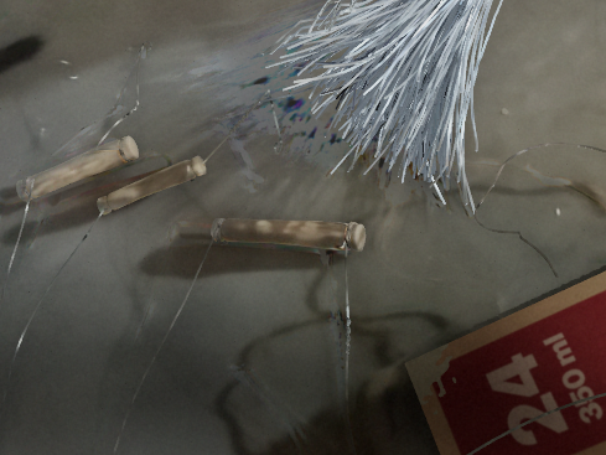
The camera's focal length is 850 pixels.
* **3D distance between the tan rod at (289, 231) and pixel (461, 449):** 19 centimeters
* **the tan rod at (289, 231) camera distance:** 58 centimeters
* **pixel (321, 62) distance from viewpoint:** 55 centimeters
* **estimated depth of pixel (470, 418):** 49 centimeters
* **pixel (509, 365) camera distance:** 50 centimeters
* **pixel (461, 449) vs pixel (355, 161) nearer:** Pixel (461, 449)
